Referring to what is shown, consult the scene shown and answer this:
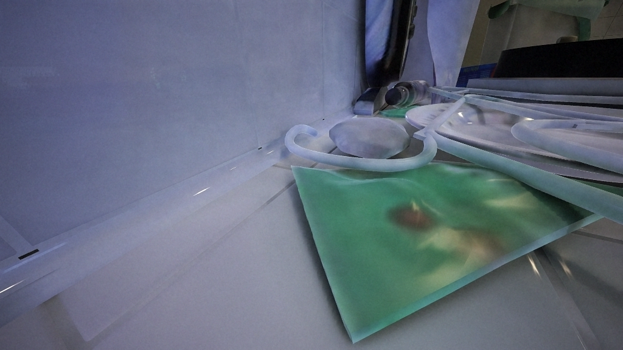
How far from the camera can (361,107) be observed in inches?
11.68

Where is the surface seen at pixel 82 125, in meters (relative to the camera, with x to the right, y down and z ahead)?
(-0.082, -0.018, 0.069)

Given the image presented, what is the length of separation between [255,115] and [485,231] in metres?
0.138

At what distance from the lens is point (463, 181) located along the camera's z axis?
0.271 feet

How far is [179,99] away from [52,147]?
0.046 metres

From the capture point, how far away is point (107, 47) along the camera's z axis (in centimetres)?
7.0

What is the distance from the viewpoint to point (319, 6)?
0.179 m

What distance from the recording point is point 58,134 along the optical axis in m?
0.064

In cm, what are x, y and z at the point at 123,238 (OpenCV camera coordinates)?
(-8.0, 2.7, 8.1)

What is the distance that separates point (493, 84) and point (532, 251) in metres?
0.326

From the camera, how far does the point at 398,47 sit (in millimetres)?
270

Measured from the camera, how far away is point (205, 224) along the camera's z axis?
0.090 meters

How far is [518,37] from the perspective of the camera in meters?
0.591

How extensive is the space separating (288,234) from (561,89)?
1.182 feet

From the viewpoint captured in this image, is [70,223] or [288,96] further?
[288,96]

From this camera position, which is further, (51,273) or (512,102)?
(512,102)

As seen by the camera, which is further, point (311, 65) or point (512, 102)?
point (512, 102)

